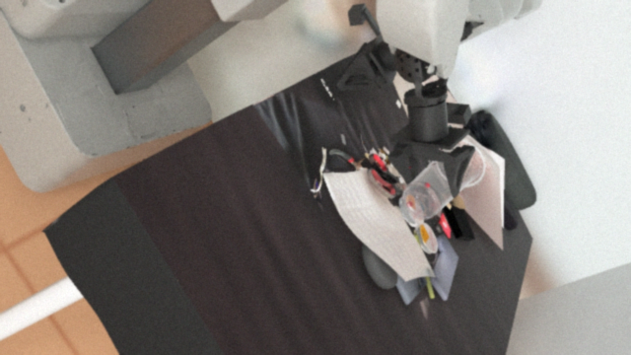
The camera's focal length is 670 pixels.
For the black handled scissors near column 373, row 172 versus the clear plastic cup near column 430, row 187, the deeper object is the black handled scissors.
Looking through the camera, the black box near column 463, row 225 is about 1.44 m away.
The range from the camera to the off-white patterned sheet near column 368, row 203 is 1.13 m.
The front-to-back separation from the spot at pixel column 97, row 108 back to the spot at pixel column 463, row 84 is 0.39 m.
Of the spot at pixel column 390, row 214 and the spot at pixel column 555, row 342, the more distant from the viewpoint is the spot at pixel column 555, row 342.
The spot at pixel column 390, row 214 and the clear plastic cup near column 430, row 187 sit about 0.19 m from each other.
